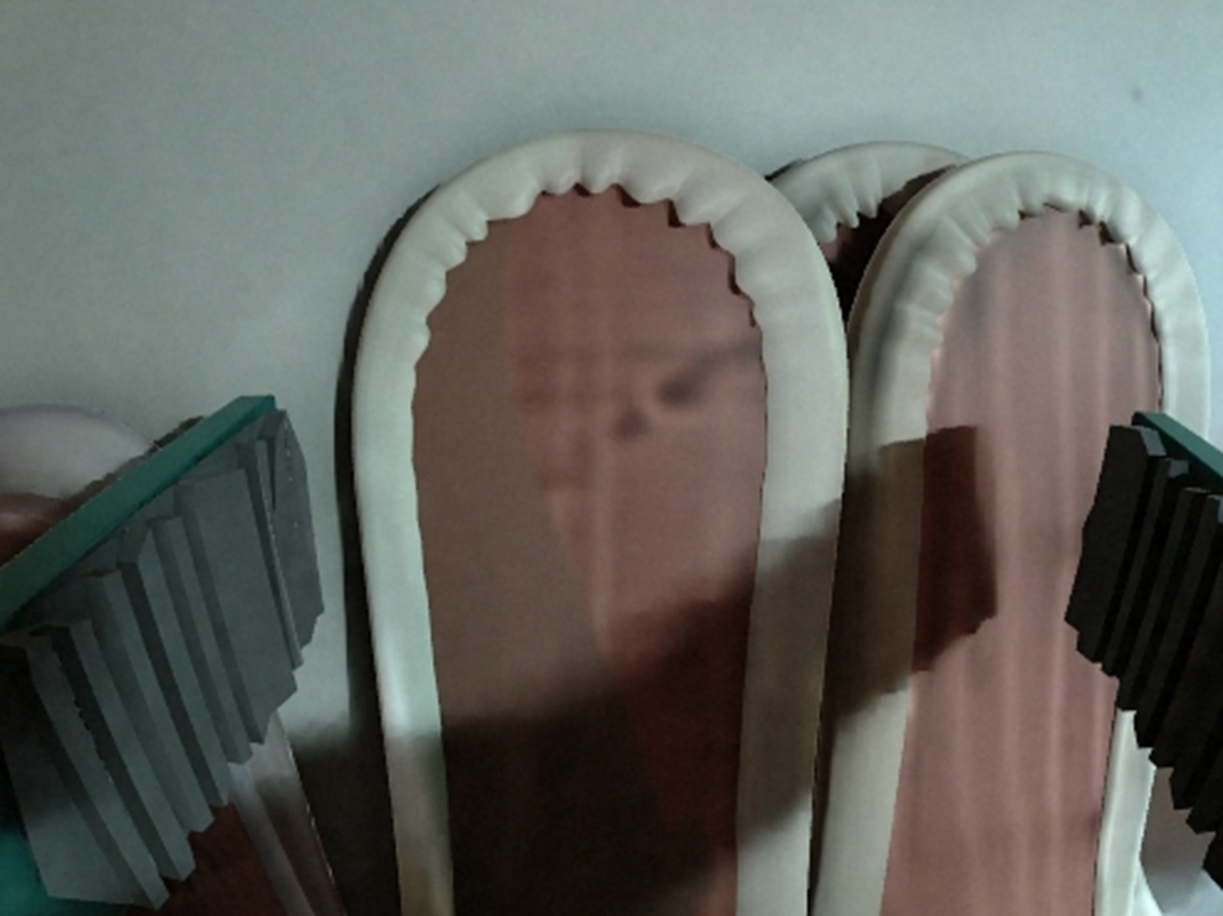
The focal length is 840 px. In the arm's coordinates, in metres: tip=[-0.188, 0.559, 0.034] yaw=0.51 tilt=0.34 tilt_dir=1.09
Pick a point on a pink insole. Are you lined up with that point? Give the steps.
Pink insole: at (610, 451)
Where the gripper would land: (676, 488)
Gap right in the picture ≈ -0.007 m
Gap up in the picture ≈ 0.004 m
Picture right, in the arm's axes = (cos(yaw), sin(yaw)) = (cos(0.51), sin(0.51)) = (0.873, 0.488)
Picture up, in the arm's axes = (-sin(yaw), cos(yaw)) = (-0.488, 0.873)
Move = gap right × picture right + gap up × picture up = -0.007 × (0.873, 0.488) + 0.004 × (-0.488, 0.873) = (-0.008, 0.000) m
New position = tip + move = (-0.188, 0.559) + (-0.008, 0.000) = (-0.196, 0.559) m
Length of the move = √((-0.008)² + 0.000²) = 0.008 m
Lined up (within 0.02 m)? 0.008 < 0.02, so yes
